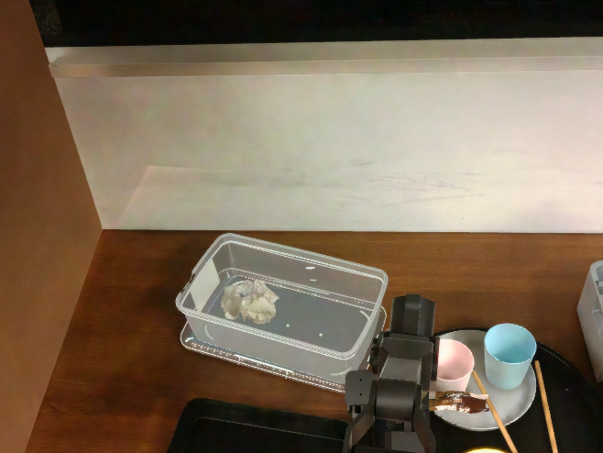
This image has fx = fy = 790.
The distance between the lens and the grey dishwasher rack at pixel 599,289 is 1.3 meters.
The range from the camera to the surface at 579,172 is 1.4 meters.
The clear lid at pixel 276,370 has a depth from the camera of 1.3 meters.
The camera sees the blue cup at pixel 500,369 at a depth of 1.2 meters.
A straight line from the clear lid at pixel 276,370 to the blue cup at pixel 500,369 would be 0.4 meters long.
From the lens, the clear plastic bin at pixel 323,292 is about 1.4 meters away.
The white crumpled tissue at pixel 248,304 is at a depth of 1.3 meters.
The surface at 187,78 and the clear plastic bin at pixel 323,292 sit about 0.4 meters from each other.
